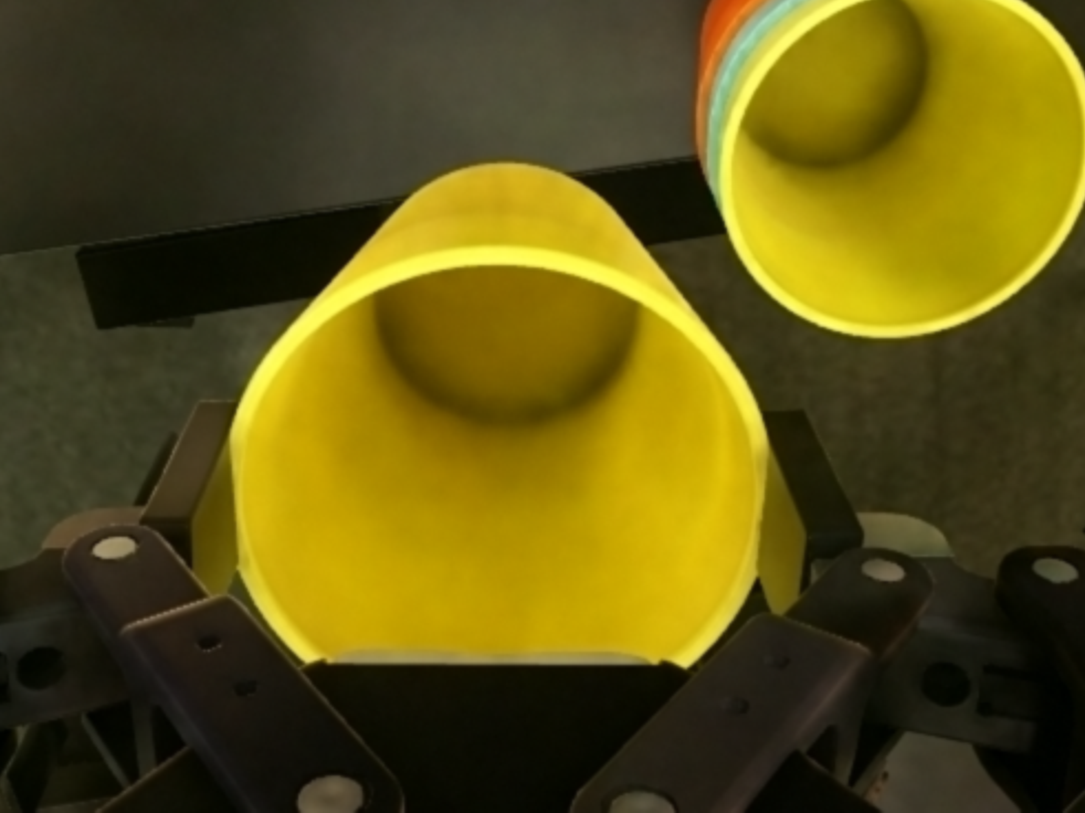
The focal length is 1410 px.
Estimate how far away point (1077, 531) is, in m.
1.336
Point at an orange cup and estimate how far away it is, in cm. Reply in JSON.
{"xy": [734, 14], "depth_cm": 32.4}
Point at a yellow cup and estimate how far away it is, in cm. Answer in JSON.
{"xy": [555, 378], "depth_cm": 28.2}
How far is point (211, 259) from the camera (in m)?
1.120
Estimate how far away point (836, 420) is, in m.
1.285
